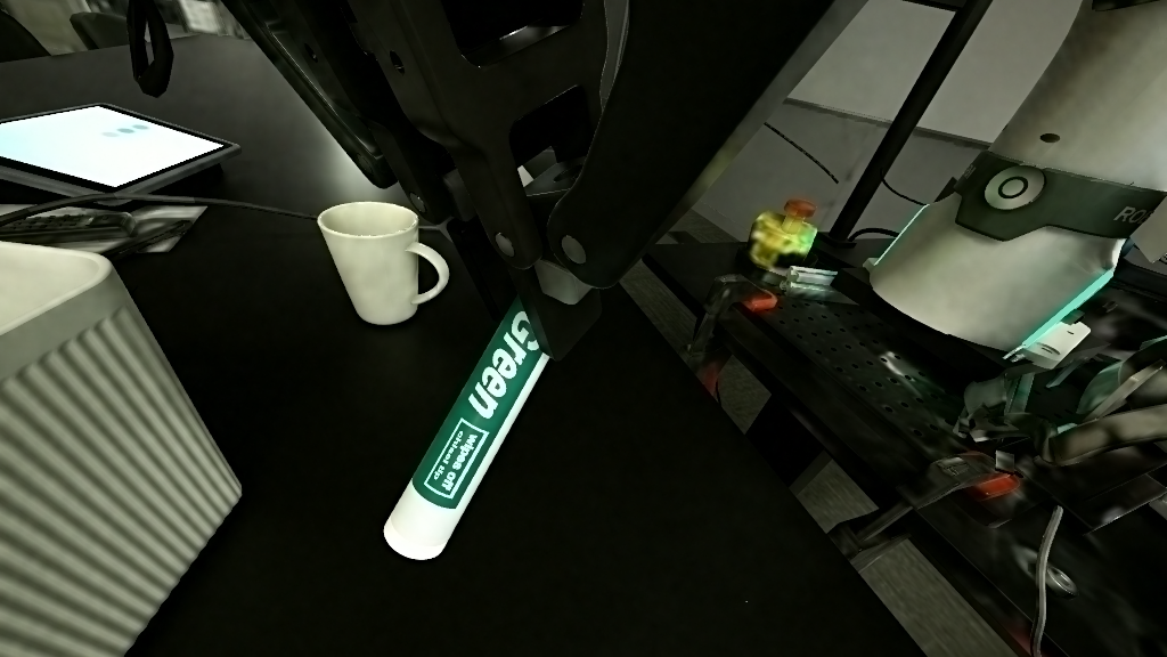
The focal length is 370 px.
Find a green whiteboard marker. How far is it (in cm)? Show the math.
Location: (404, 530)
Opposite edges: (446, 417), (498, 447)
Apparent size = √((498 − 446)² + (447 − 417)²) = 60 px
Real size ≈ 1.7 cm
Distance = focal length × real size / apparent size = 370 × 1.7 / 60 = 10.5 cm
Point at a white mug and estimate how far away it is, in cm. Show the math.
Location: (389, 269)
Opposite edges: (340, 277), (418, 238)
Apparent size = √((418 − 340)² + (277 − 238)²) = 87 px
Real size ≈ 8.0 cm
Distance = focal length × real size / apparent size = 370 × 8.0 / 87 = 34.0 cm
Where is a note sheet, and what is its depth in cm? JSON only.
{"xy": [160, 217], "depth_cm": 48.9}
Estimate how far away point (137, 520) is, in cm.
17.0
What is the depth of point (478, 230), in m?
0.09
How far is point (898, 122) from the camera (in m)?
0.57
